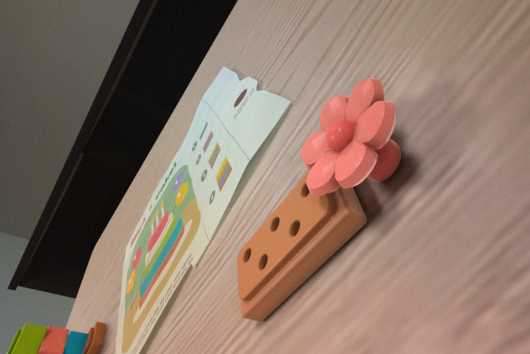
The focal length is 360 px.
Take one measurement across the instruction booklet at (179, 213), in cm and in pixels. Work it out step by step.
True size ~ 23.7 cm
Edges: (118, 320), (257, 81)
Size in pixels = sqrt((257 - 118)**2 + (320 - 81)**2) = 276 px
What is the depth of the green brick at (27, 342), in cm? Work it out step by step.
True size ~ 2.4 cm
Edges: (14, 337), (39, 348)
Size in pixels = sqrt((39 - 14)**2 + (348 - 337)**2) = 27 px
Depth = focal length * true size / size in pixels = 360 * 2.4 / 27 = 32.0 cm
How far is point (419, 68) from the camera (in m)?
0.129
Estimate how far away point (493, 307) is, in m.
0.077
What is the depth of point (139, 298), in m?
0.289
